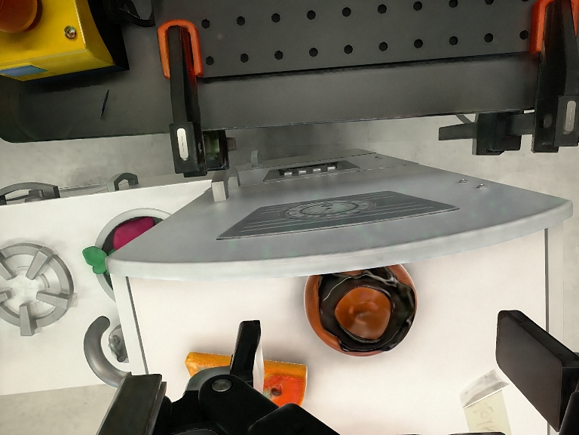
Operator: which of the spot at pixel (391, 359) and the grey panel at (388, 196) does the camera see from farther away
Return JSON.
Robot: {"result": "grey panel at (388, 196)"}
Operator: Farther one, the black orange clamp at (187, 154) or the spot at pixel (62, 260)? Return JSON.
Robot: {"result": "spot at pixel (62, 260)"}
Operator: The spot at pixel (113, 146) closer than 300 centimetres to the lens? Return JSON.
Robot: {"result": true}
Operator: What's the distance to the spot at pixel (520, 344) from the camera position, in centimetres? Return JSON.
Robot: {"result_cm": 13.6}
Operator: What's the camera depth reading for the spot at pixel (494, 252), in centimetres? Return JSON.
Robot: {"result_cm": 23.6}
